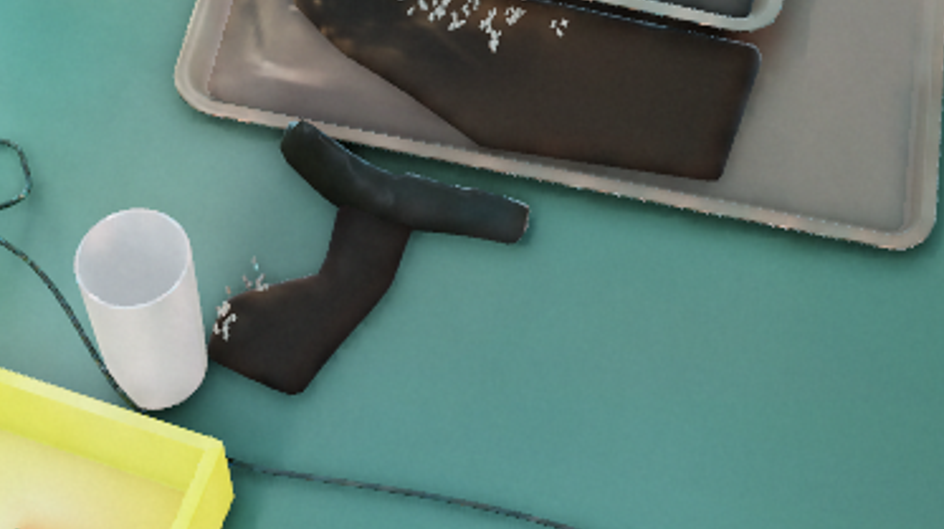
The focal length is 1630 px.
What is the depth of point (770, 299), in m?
1.216
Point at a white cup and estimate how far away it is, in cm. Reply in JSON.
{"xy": [155, 264], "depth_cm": 110.2}
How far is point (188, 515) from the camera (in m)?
1.055
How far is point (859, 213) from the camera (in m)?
1.249
